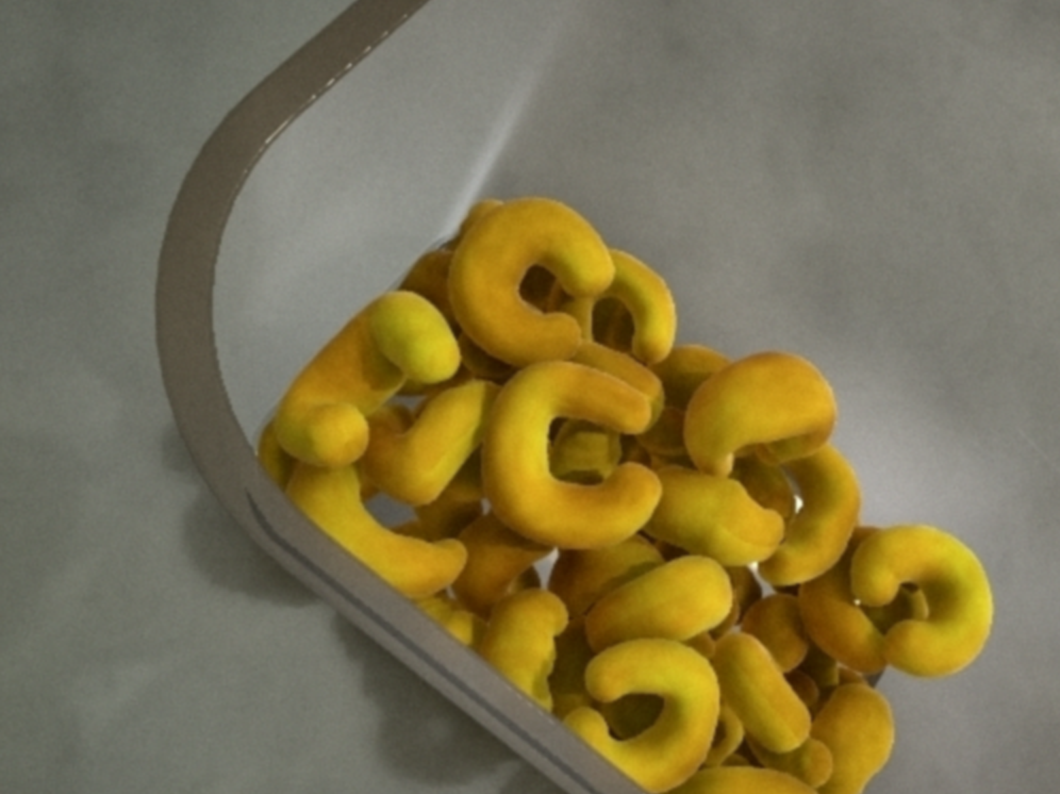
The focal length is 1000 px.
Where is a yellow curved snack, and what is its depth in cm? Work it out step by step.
Pixel: (741, 414)
Edge pixels: (683, 428), (832, 392)
Apparent span = √((832 - 683)² + (428 - 392)²) = 153 px
True span ≈ 3.0 cm
Depth = focal length × true span / apparent span = 1000 × 3.0 / 153 = 19.6 cm
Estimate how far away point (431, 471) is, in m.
0.182
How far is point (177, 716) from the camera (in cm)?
19.5
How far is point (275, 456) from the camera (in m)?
0.192
